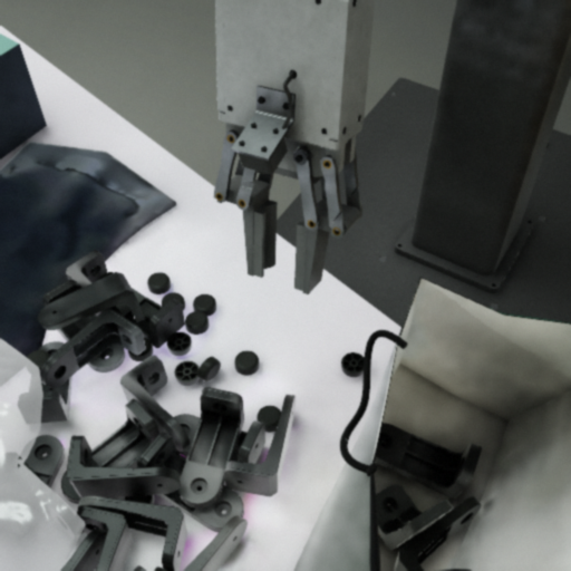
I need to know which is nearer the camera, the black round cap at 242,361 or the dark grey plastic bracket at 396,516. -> the dark grey plastic bracket
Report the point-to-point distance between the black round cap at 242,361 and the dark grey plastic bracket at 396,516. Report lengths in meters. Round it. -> 0.20 metres
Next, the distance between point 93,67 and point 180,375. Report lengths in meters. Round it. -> 1.80 metres
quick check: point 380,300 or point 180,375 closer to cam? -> point 180,375
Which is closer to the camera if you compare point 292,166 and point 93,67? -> point 292,166
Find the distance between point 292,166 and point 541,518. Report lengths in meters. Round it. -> 0.29 metres
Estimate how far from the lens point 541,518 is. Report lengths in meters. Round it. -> 0.52 metres
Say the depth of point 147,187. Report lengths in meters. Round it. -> 0.86 metres
